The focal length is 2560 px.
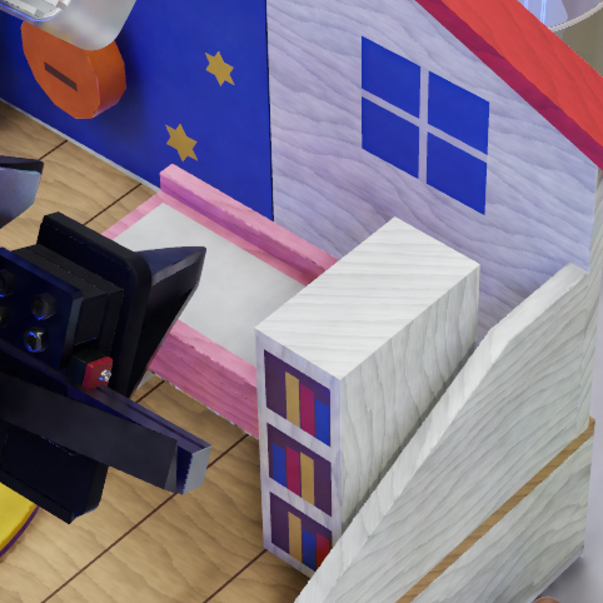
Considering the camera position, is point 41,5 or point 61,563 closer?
point 41,5

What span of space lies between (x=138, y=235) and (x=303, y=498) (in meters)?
0.09

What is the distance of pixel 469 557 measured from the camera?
0.64 meters

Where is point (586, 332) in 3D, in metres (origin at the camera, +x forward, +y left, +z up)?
(0.635, -0.070, -0.008)

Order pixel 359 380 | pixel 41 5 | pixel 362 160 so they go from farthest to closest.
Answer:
pixel 362 160 > pixel 359 380 > pixel 41 5

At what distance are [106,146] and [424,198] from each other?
12.6 cm

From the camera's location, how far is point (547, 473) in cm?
65.7

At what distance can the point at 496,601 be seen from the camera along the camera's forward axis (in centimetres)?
66.9

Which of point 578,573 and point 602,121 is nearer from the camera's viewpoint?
point 602,121

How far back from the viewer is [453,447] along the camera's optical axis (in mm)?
606

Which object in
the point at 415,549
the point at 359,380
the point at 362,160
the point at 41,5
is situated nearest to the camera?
the point at 41,5

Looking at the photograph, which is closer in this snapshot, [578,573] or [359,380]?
[359,380]

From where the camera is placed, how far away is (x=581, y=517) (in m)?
0.69

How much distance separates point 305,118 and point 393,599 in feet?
0.42

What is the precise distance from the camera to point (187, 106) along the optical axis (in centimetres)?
70.0

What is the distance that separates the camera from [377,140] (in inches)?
25.55

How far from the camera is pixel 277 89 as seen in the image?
0.67 meters

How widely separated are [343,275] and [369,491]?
53 millimetres

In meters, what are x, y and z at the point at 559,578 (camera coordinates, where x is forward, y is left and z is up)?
(0.696, -0.070, -0.075)

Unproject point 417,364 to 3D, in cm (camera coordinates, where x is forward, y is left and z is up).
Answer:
(59.5, -2.7, -1.5)

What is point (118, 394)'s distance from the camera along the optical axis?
0.52 m

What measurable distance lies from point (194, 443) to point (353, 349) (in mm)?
80

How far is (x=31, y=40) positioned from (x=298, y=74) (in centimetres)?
9.3
